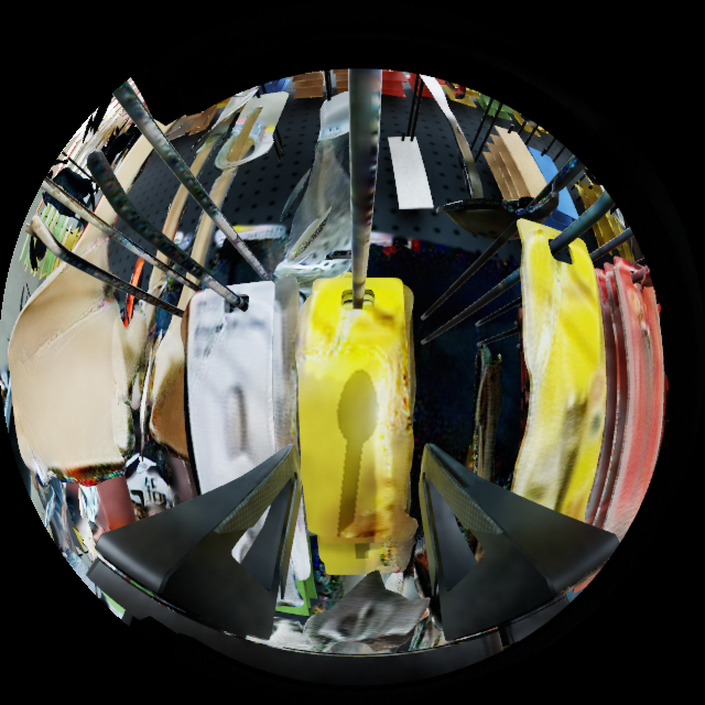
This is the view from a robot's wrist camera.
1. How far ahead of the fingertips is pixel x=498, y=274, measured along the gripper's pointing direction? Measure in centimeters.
24.2cm from the fingertips.
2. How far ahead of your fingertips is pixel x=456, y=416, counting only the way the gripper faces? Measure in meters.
I'd say 0.166m.
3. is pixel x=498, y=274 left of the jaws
no
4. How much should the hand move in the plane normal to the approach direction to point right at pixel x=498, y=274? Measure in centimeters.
Move 19.9cm right and 8.0cm up.
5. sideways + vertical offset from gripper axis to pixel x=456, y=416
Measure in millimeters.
Move 124mm right and 96mm down.
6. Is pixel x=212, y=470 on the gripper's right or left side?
Left, no doubt.
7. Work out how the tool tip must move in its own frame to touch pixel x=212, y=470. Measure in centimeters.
It's 8.1cm left, 2.6cm down and 0.6cm forward.
